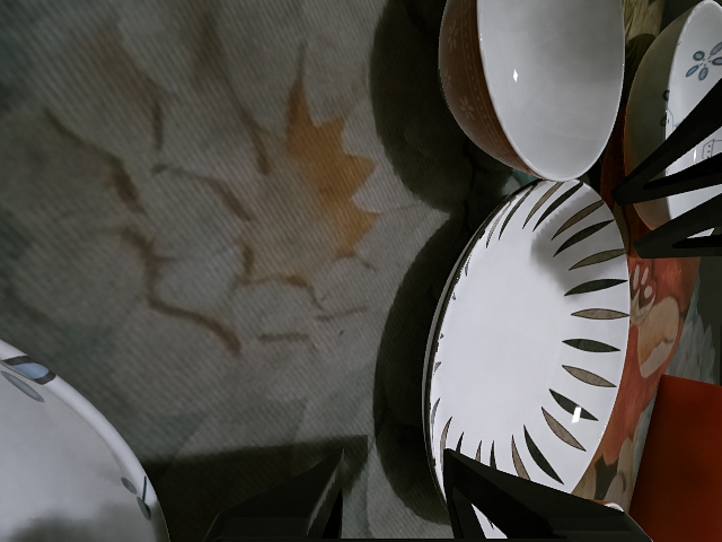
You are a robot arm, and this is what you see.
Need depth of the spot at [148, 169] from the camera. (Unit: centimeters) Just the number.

11.7

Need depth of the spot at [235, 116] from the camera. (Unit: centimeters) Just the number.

13.0

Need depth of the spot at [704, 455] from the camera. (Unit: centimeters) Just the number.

36.6

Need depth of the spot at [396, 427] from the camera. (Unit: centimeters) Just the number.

18.9

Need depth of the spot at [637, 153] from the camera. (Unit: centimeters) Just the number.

26.8

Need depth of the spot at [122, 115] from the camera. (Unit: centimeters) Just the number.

11.1

